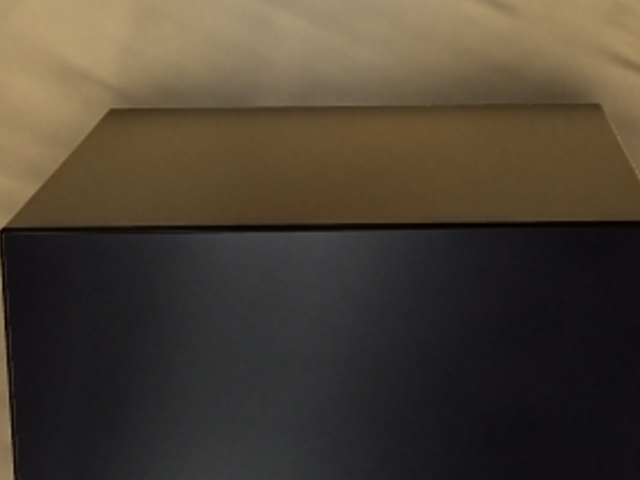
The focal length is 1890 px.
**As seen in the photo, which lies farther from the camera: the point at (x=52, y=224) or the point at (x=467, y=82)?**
The point at (x=467, y=82) lies farther out.

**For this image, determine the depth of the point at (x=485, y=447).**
Somewhere near 19.1 centimetres.

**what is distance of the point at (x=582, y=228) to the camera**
I'd estimate 18.5 centimetres.

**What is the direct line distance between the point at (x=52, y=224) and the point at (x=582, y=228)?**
I'd say 5.2 centimetres.

